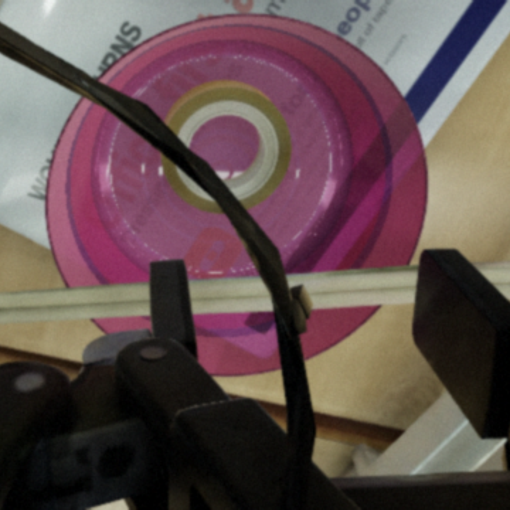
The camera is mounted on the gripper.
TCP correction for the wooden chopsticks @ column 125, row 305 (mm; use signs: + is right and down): [-36, 41]
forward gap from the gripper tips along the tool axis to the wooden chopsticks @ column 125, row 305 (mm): 77
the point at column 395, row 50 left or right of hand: right
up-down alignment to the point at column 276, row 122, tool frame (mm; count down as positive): -10
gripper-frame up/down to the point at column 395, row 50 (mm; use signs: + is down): -31
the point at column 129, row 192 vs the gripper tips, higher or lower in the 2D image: higher
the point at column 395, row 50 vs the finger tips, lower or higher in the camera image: higher
